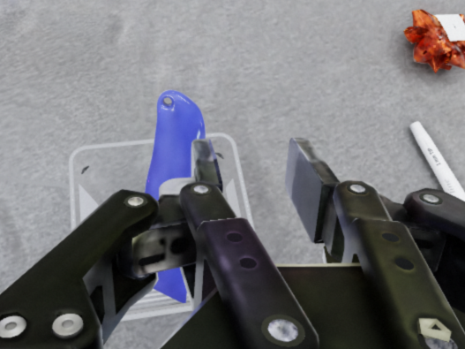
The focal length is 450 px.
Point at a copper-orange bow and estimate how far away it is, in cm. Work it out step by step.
Location: (437, 44)
Opposite edges: (437, 71), (443, 15)
Apparent size = √((443 − 437)² + (71 − 15)²) = 56 px
True size ≈ 4.8 cm
Distance from the camera = focal length × true size ÷ apparent size = 450 × 4.8 ÷ 56 = 38.6 cm
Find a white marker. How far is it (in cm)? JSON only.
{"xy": [432, 157], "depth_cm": 36.0}
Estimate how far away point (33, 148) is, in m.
0.35
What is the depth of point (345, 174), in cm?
35.9
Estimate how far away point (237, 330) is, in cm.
7.8
